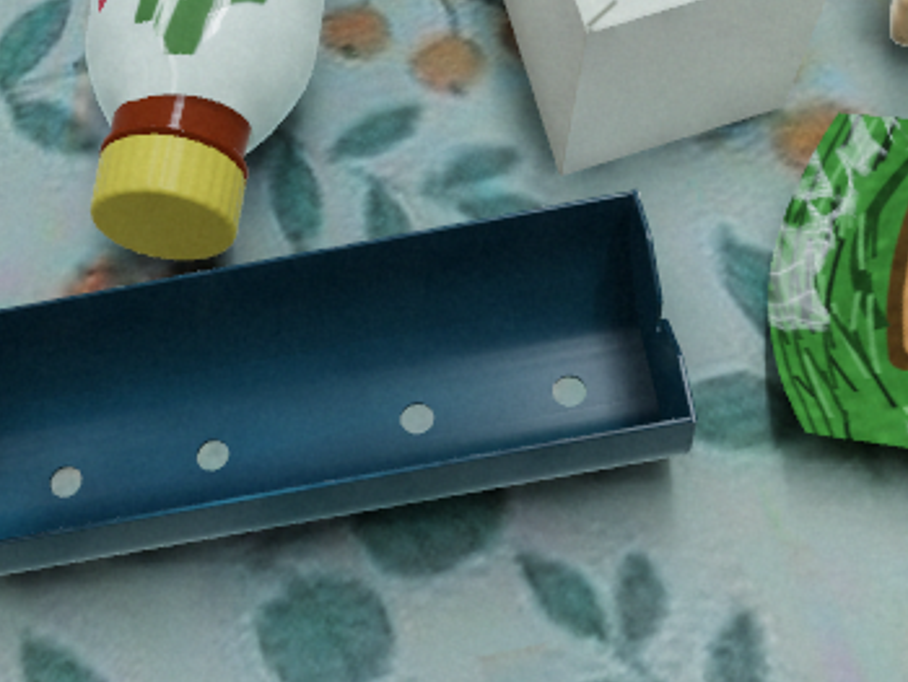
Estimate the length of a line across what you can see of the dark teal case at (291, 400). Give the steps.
Actual span ≈ 6.1 cm
Endpoints: (267, 259), (313, 521)
Apparent span = √((313 − 267)² + (521 − 259)²) = 266 px
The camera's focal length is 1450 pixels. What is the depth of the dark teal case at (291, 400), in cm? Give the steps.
Distance from the camera = focal length × actual span / apparent span = 1450 × 6.1 / 266 = 33.3 cm
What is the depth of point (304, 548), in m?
0.346
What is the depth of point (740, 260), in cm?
36.2
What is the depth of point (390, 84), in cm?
39.8
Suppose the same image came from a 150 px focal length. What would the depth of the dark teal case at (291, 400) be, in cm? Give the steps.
Distance from the camera = focal length × actual span / apparent span = 150 × 6.1 / 266 = 3.4 cm
